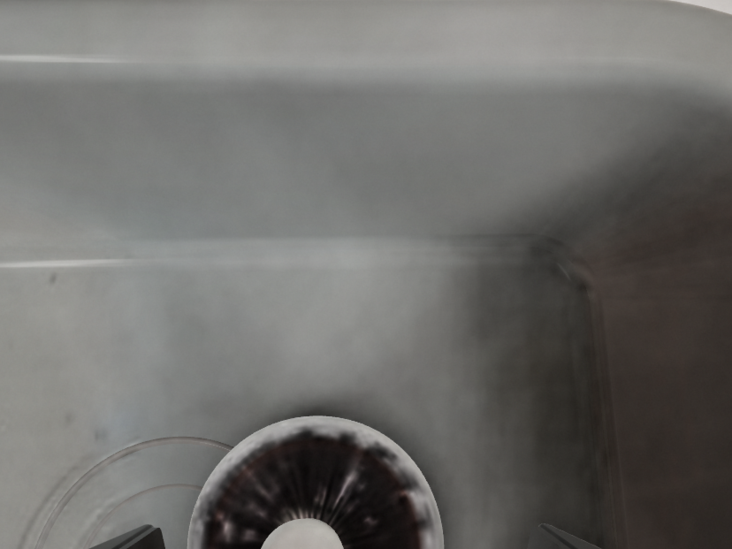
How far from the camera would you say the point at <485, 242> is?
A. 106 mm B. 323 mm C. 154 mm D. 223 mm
C. 154 mm

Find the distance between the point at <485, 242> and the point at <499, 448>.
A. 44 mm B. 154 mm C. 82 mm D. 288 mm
A. 44 mm

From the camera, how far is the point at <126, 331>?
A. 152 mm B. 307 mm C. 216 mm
A. 152 mm

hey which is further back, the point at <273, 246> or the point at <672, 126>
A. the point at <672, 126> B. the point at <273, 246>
B. the point at <273, 246>

